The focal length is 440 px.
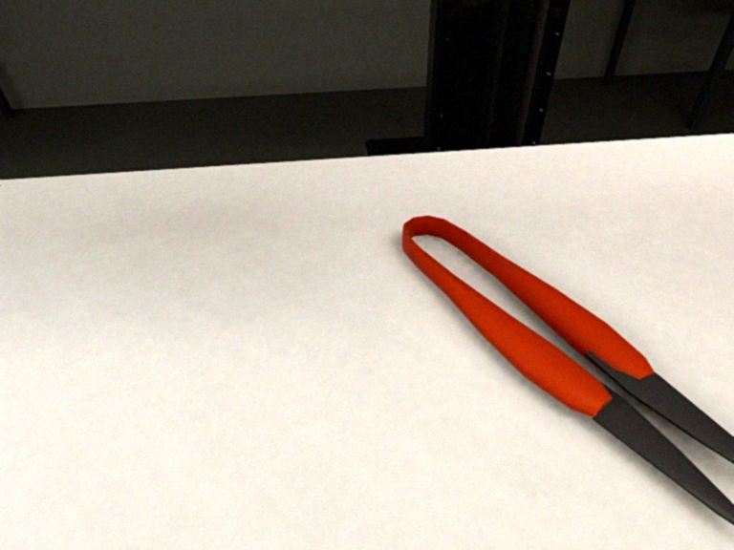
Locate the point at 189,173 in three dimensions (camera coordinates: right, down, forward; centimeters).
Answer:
(-7.9, -4.5, 19.6)

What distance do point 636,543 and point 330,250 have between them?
0.347 feet

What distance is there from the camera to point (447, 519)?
0.078 metres

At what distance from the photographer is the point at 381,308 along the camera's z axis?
122mm

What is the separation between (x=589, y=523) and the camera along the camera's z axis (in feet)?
0.252

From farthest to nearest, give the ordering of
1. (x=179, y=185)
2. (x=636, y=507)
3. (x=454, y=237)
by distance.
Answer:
1. (x=179, y=185)
2. (x=454, y=237)
3. (x=636, y=507)

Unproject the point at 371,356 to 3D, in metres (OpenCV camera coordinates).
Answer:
(0.001, 0.020, 0.108)

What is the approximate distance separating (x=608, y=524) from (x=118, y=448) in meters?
0.095

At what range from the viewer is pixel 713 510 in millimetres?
74

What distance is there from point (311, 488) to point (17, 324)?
0.097 m

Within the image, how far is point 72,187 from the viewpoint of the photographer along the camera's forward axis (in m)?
0.188

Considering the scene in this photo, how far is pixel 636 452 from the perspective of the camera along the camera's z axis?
83 millimetres

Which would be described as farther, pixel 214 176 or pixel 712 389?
pixel 214 176

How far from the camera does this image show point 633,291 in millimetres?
125

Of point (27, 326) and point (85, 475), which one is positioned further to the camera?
point (27, 326)

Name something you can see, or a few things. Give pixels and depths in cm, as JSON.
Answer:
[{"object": "small red scissors", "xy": [664, 401], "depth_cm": 8.9}]

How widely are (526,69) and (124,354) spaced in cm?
55.4

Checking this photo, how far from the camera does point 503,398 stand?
0.098 metres
